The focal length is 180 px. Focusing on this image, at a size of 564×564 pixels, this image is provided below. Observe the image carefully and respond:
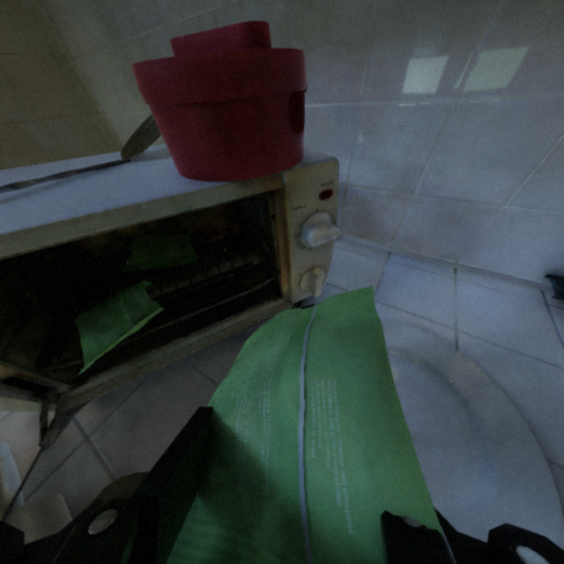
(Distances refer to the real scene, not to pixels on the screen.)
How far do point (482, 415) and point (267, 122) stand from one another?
0.317 metres

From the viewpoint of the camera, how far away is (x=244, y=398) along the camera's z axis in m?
0.077

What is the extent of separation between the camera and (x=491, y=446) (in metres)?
0.164

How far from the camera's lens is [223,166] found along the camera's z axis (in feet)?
0.424

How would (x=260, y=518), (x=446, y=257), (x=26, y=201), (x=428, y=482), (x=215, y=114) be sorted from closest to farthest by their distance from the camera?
(x=260, y=518), (x=215, y=114), (x=26, y=201), (x=428, y=482), (x=446, y=257)

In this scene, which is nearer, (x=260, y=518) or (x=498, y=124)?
(x=260, y=518)

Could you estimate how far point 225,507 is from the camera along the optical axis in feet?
0.206

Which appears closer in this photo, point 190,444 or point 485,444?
point 190,444

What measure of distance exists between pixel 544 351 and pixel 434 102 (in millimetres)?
341

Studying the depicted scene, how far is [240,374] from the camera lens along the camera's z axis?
0.089 metres

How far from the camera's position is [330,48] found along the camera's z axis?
246 millimetres

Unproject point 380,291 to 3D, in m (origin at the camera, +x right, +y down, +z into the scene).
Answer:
(0.167, 0.016, 0.310)

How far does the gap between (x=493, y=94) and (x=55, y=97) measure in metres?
0.946

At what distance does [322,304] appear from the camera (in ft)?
0.328

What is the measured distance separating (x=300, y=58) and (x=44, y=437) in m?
0.368

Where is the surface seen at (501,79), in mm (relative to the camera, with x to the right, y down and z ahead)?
(236, -217, 196)

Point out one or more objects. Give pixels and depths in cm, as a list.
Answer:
- red container [229,129]: 11.5 cm
- green packet [122,312]: 19.5 cm

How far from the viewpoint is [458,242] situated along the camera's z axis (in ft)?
1.023
